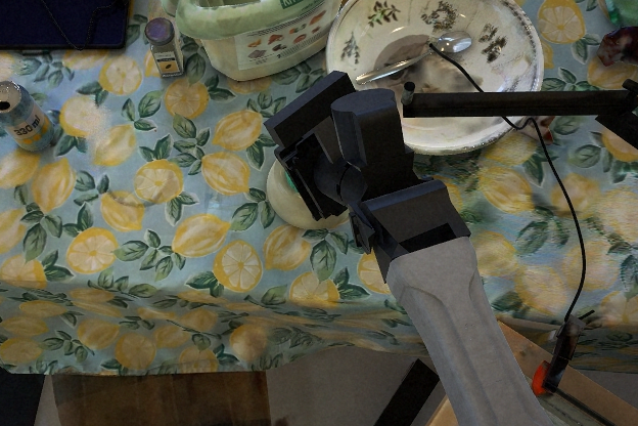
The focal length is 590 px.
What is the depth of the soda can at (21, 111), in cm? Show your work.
True size ≈ 6.5 cm
Edges: (4, 129), (34, 100)
Size in pixels = √((34 − 4)² + (129 − 100)²) = 42 px
Distance from the camera = focal length × true size ÷ size in pixels = 590 × 6.5 ÷ 42 = 91.3 cm
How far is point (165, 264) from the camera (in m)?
0.911
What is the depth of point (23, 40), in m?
1.048
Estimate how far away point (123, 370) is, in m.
1.151
